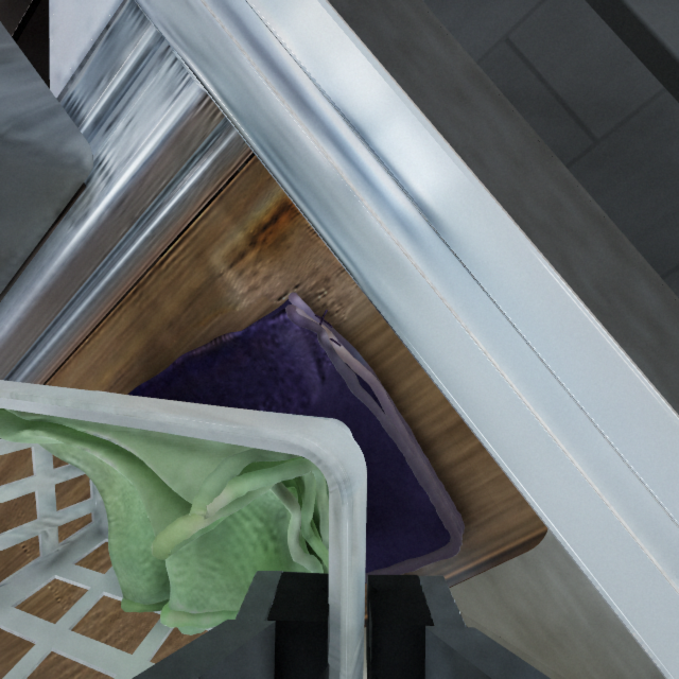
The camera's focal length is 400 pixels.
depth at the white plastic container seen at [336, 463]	5.3 centimeters
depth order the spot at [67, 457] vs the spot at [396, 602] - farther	The spot at [67, 457]
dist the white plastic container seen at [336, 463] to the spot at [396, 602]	3.3 centimeters
